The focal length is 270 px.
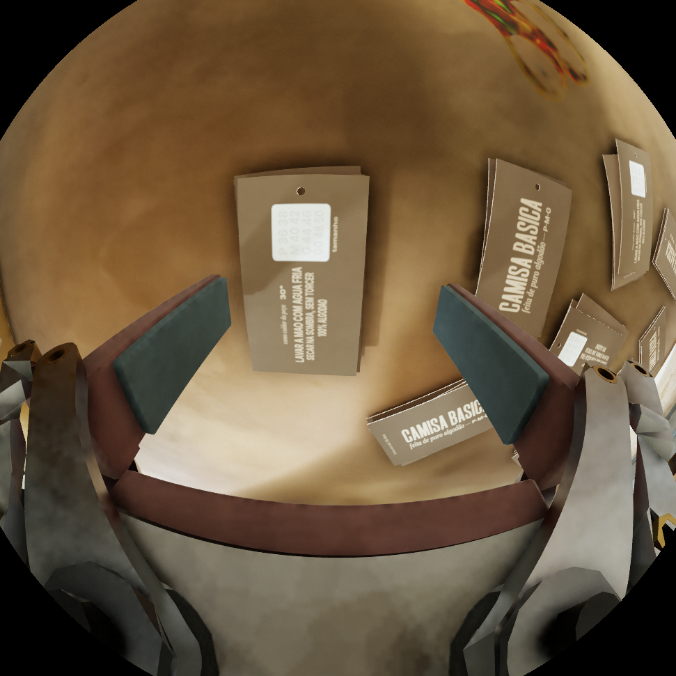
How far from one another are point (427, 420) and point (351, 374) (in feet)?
0.207

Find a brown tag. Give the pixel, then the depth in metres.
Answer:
(404, 441), 0.160 metres

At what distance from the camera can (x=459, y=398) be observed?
14.3 cm

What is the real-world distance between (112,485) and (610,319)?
253mm

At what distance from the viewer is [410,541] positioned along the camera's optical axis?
0.018 metres

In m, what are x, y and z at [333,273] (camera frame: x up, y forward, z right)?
(0.025, 0.103, -0.002)

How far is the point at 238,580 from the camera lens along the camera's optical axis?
0.044 feet

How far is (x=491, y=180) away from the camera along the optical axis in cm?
9.0

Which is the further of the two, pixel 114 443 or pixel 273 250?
pixel 273 250

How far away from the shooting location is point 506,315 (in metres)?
0.118

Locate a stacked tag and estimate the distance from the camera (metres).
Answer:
(300, 330), 0.115 metres

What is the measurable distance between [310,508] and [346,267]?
9.2 cm

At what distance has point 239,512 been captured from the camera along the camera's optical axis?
1.9cm

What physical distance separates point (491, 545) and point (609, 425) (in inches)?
0.92

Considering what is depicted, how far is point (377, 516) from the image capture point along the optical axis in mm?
20

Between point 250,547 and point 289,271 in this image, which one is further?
point 289,271

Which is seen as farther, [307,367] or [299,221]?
[307,367]

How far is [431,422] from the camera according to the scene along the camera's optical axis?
15.2 cm

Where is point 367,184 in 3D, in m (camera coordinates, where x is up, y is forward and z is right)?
(0.056, 0.086, 0.011)
